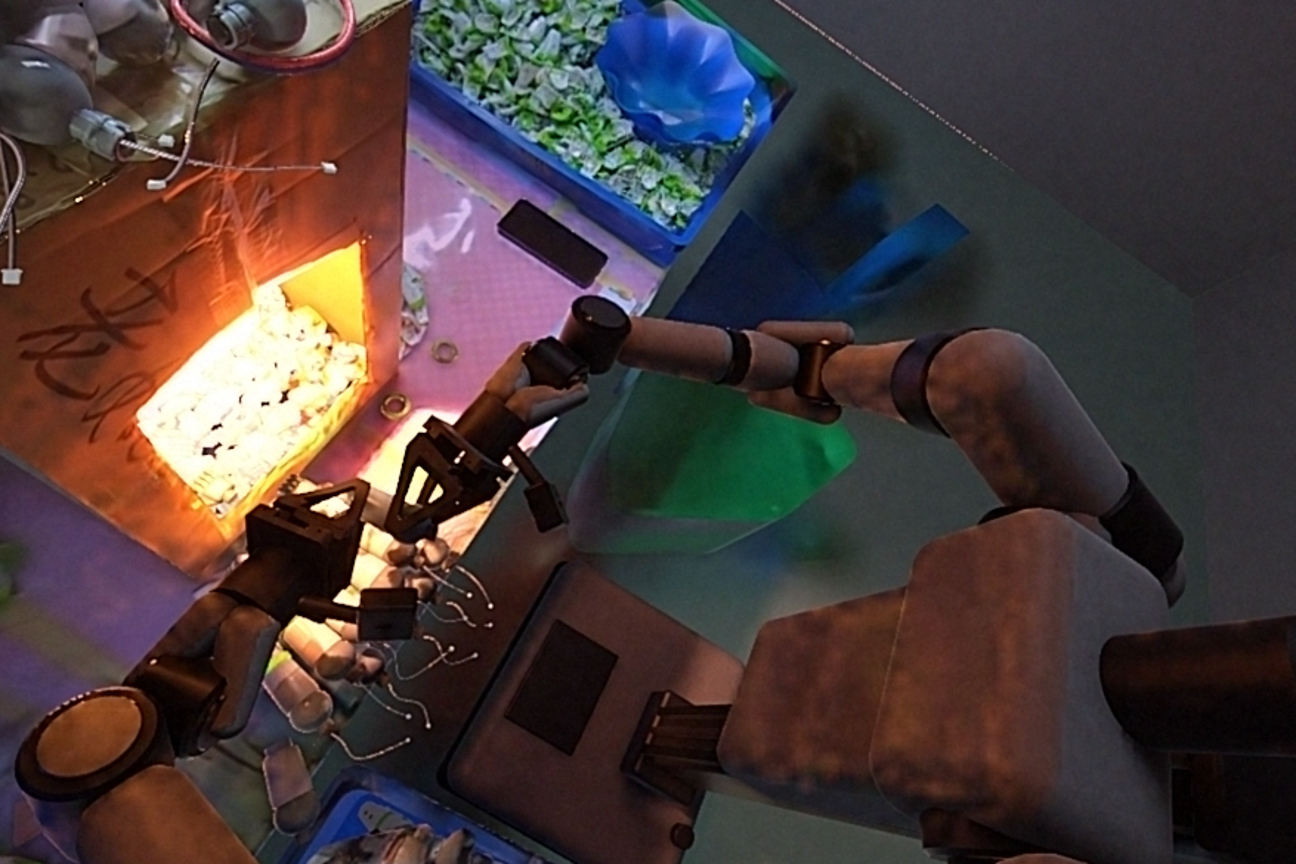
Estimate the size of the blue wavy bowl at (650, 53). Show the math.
True size ≈ 22.5 cm
Edges: (640, 11), (713, 143)
Apparent size = √((713 − 640)² + (143 − 11)²) = 151 px
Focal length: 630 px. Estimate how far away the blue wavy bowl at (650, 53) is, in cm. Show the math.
Depth = focal length × true size ÷ apparent size = 630 × 22.5 ÷ 151 = 93.9 cm
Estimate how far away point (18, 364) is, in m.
0.29
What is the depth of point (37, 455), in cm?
34.2
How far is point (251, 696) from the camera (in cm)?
42.8
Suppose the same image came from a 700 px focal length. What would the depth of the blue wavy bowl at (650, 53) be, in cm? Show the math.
Depth = focal length × true size ÷ apparent size = 700 × 22.5 ÷ 151 = 104.3 cm
